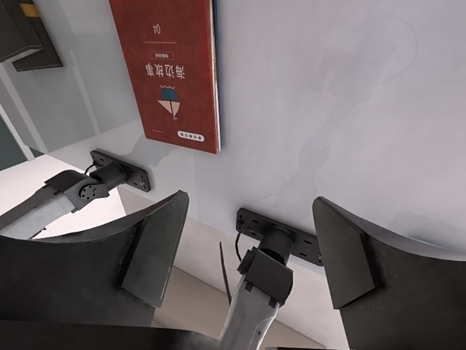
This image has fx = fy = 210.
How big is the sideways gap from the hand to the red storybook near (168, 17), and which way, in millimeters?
116 left
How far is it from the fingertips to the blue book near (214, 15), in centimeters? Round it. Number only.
27
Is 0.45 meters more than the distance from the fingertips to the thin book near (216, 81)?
yes
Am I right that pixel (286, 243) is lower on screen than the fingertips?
yes
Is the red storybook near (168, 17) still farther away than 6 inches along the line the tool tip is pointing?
yes
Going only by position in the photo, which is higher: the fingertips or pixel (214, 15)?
pixel (214, 15)
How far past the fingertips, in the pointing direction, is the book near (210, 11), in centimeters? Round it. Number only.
25
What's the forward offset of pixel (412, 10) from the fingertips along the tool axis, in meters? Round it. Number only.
0.19
